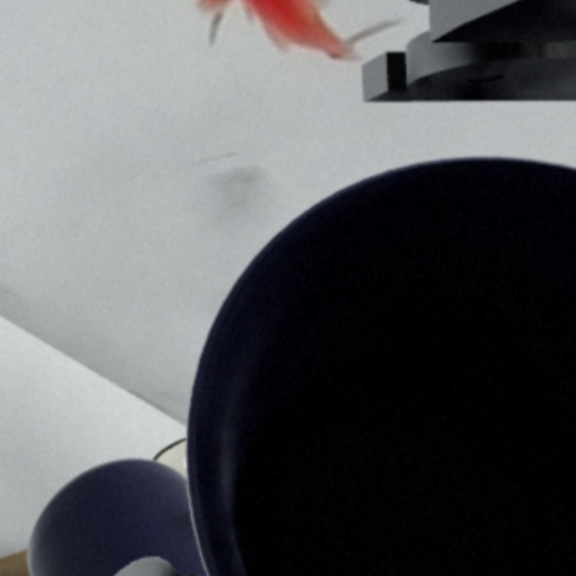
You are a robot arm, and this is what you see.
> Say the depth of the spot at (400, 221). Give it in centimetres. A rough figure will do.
The depth is 11 cm.
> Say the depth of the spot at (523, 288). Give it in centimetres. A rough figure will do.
The depth is 13 cm.
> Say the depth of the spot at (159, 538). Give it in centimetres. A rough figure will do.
The depth is 25 cm.
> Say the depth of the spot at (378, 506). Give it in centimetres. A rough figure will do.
The depth is 17 cm.
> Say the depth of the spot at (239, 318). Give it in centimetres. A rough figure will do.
The depth is 9 cm.
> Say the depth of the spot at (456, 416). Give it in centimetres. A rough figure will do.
The depth is 18 cm.
